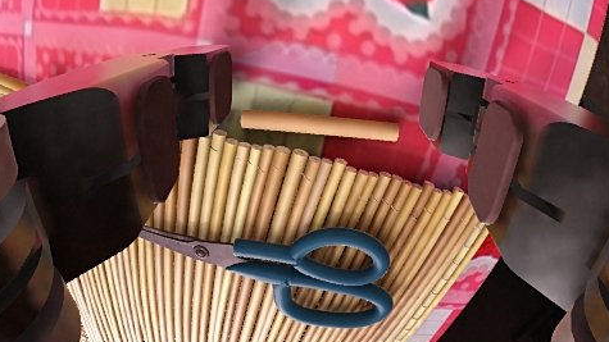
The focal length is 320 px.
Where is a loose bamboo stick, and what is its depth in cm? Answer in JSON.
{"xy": [321, 127], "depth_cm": 16.0}
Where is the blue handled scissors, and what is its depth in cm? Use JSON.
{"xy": [212, 252], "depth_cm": 17.9}
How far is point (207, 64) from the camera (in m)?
0.108
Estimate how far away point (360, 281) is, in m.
0.183
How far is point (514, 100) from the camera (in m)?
0.065
